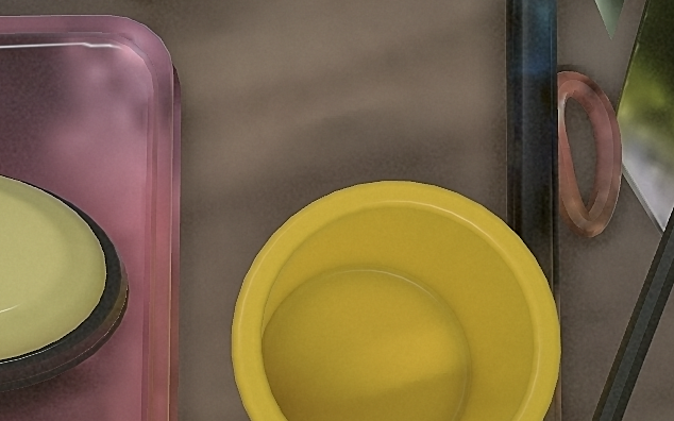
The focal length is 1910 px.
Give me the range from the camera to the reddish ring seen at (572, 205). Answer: 55.2 centimeters
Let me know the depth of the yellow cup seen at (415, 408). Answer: 53.4 centimeters
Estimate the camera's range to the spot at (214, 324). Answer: 53.3 centimeters
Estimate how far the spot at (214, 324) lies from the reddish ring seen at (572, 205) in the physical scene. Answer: 10.9 centimeters
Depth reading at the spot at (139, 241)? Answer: 47.4 centimeters
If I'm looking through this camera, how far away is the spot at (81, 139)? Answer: 47.8 centimeters
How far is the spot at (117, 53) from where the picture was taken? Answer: 48.5 centimeters
